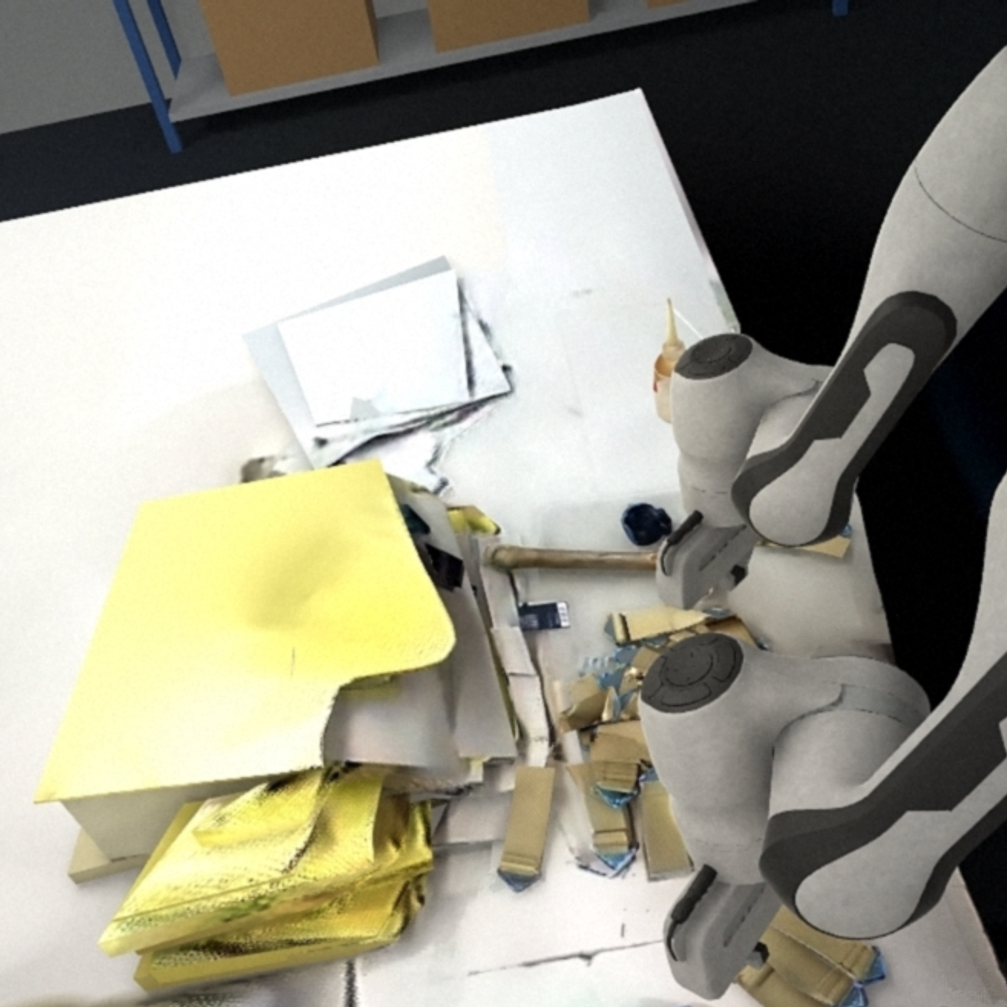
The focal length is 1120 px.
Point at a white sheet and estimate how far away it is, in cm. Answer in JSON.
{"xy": [331, 345], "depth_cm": 174.5}
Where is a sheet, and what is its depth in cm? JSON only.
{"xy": [279, 371], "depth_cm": 173.2}
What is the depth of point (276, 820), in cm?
103.8
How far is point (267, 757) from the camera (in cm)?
105.4
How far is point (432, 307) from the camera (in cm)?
177.5
